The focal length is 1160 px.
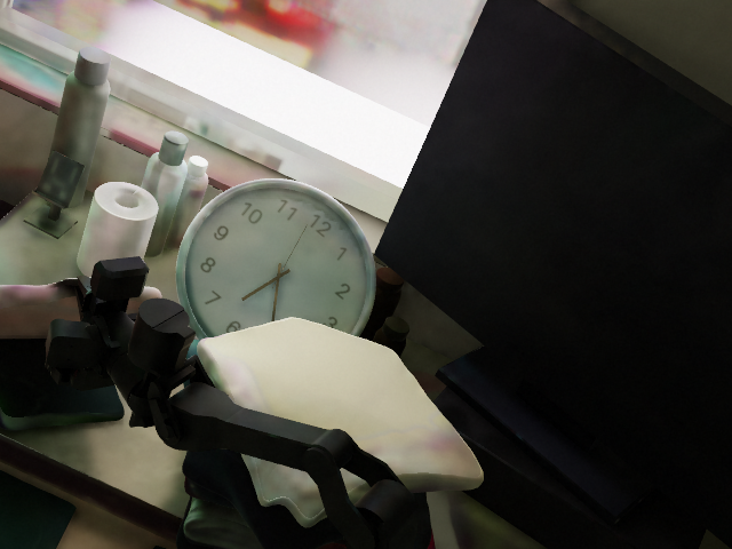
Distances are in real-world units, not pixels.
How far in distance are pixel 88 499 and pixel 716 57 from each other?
104.6cm

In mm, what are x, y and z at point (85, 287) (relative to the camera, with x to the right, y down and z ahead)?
(-337, 16, 1384)

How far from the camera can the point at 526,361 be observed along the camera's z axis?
171.1 cm

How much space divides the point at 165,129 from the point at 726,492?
108.2 cm

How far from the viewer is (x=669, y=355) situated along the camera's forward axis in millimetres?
1562

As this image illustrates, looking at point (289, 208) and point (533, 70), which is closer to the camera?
point (533, 70)

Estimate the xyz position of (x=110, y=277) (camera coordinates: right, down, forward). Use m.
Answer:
(-0.289, 0.003, 1.303)

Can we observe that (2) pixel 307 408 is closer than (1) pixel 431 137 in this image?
Yes

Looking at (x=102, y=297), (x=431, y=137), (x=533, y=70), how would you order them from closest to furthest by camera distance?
(x=102, y=297) < (x=533, y=70) < (x=431, y=137)

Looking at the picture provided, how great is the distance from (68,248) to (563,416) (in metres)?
0.817

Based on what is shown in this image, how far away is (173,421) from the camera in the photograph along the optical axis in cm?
125.7

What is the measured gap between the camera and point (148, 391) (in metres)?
1.261

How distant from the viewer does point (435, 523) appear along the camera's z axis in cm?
164.0

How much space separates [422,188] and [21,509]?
0.737m

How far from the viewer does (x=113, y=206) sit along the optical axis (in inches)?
68.48

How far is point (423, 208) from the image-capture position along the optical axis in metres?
1.761

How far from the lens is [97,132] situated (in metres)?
1.852
